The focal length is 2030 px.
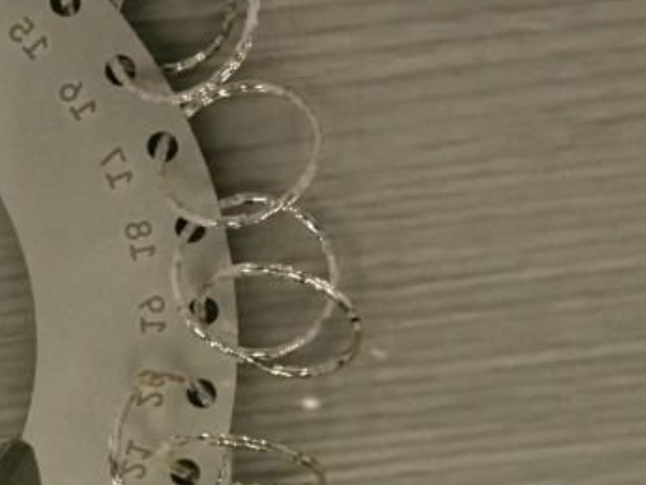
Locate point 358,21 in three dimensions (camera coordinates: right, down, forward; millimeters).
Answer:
(5, -30, 273)

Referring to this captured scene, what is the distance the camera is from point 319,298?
0.280 meters

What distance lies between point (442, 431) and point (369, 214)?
0.106ft

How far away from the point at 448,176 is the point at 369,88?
16 millimetres

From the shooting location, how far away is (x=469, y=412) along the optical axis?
28.1 centimetres

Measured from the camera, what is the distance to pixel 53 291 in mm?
274

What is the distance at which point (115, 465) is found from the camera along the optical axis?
0.854ft

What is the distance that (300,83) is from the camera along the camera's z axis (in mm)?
275

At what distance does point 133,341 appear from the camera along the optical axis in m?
0.275

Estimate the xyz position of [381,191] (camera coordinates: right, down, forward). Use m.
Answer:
(0.008, -0.007, 0.277)

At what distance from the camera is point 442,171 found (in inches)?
10.86

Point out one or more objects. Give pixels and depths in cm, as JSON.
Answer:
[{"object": "silver keyring", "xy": [118, 287], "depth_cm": 27.4}]

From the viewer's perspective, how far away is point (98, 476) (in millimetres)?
279
